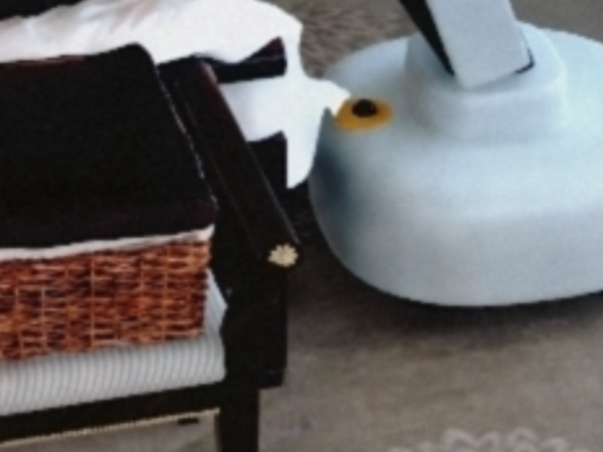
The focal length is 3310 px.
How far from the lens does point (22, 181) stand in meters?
4.562

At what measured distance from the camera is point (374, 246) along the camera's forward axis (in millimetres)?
5066

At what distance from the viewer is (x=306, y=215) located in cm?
542.0

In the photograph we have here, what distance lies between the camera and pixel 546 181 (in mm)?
5015

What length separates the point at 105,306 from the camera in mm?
4277

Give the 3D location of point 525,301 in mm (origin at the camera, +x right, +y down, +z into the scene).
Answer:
(341, 115, 5081)

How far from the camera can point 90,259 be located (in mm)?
4199

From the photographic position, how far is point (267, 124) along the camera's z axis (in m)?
4.776

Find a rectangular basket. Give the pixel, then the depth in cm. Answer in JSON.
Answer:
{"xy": [90, 197], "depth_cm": 459.9}

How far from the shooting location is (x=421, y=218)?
499.9 cm

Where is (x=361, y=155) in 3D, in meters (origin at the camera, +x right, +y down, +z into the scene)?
(0.091, -0.108, 5.078)
